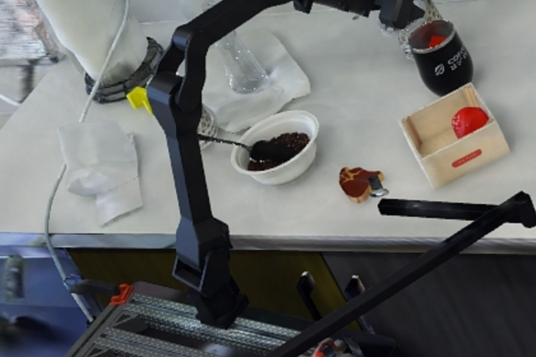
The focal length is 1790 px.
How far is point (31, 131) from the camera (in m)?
3.384
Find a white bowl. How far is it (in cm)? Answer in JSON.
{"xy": [254, 135], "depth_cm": 297.7}
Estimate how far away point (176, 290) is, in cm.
296.5
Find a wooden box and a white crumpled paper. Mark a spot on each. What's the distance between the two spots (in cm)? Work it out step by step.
Wooden box: at (435, 129), depth ≈ 284.9 cm
White crumpled paper: at (111, 167), depth ≈ 311.7 cm
Difference across the image ≈ 56.5 cm
Depth difference = 311.7 - 284.9 = 26.8 cm
Distance = √(difference across the image² + depth difference²) = √(56.5² + 26.8²) = 62.5 cm
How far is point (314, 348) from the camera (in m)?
2.641
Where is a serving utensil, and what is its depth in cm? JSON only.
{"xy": [268, 152], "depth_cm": 295.1}
